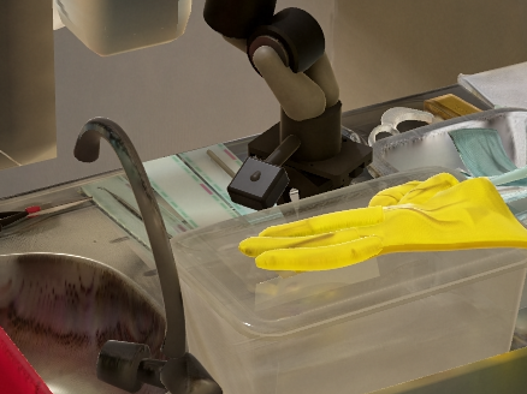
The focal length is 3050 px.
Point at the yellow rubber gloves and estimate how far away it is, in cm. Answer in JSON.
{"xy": [421, 206], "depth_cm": 267.1}
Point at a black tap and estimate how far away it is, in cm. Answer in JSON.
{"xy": [185, 382], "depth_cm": 251.8}
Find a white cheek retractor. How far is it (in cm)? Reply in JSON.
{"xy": [408, 113], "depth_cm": 310.8}
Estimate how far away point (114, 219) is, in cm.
292.8
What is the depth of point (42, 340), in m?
2.906
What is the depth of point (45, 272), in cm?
288.0
